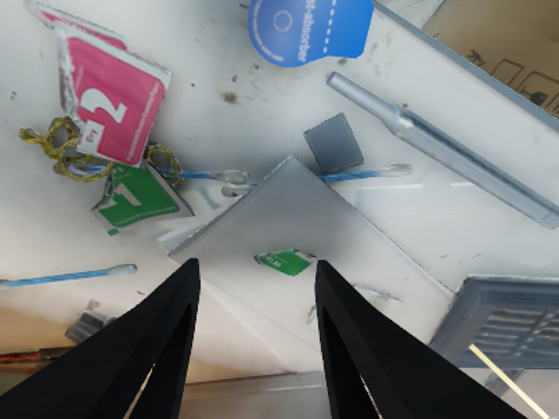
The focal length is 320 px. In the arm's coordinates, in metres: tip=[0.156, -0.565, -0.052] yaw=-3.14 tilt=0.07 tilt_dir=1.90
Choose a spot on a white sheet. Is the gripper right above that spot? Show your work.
White sheet: at (224, 256)
Spot straight below the gripper: (257, 212)
Error right in the picture ≈ -0.015 m
Error up in the picture ≈ -0.029 m
Picture right, in the arm's axes = (cos(yaw), sin(yaw)) = (cos(-3.14), sin(-3.14)) = (-1.000, -0.002)
Picture up, in the arm's axes = (-sin(yaw), cos(yaw)) = (0.002, -1.000)
Move = error right × picture right + error up × picture up = -0.015 × (-1.000, -0.002) + (-0.029) × (0.002, -1.000) = (0.015, 0.029) m
New position = tip + move = (0.156, -0.565) + (0.015, 0.029) = (0.171, -0.536) m
Length of the move = √(0.015² + 0.029²) = 0.033 m
Lined up (within 0.02 m)? 0.033 ≥ 0.02, so no
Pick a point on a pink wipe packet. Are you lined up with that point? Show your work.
Pink wipe packet: at (112, 125)
Spot straight below the gripper: (257, 212)
Error right in the picture ≈ -0.053 m
Error up in the picture ≈ 0.043 m
Picture right, in the arm's axes = (cos(yaw), sin(yaw)) = (cos(-3.14), sin(-3.14)) = (-1.000, -0.002)
Picture up, in the arm's axes = (-sin(yaw), cos(yaw)) = (0.002, -1.000)
Move = error right × picture right + error up × picture up = -0.053 × (-1.000, -0.002) + 0.043 × (0.002, -1.000) = (0.053, -0.043) m
New position = tip + move = (0.156, -0.565) + (0.053, -0.043) = (0.209, -0.608) m
Length of the move = √(0.053² + (-0.043)²) = 0.068 m
Lined up (within 0.02 m)? 0.068 ≥ 0.02, so no
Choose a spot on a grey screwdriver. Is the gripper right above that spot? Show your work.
Grey screwdriver: at (544, 210)
Spot straight below the gripper: (257, 212)
Error right in the picture ≈ 0.126 m
Error up in the picture ≈ 0.006 m
Picture right, in the arm's axes = (cos(yaw), sin(yaw)) = (cos(-3.14), sin(-3.14)) = (-1.000, -0.002)
Picture up, in the arm's axes = (-sin(yaw), cos(yaw)) = (0.002, -1.000)
Move = error right × picture right + error up × picture up = 0.126 × (-1.000, -0.002) + 0.006 × (0.002, -1.000) = (-0.126, -0.006) m
New position = tip + move = (0.156, -0.565) + (-0.126, -0.006) = (0.030, -0.571) m
Length of the move = √((-0.126)² + (-0.006)²) = 0.126 m
Lined up (within 0.02 m)? 0.126 ≥ 0.02, so no
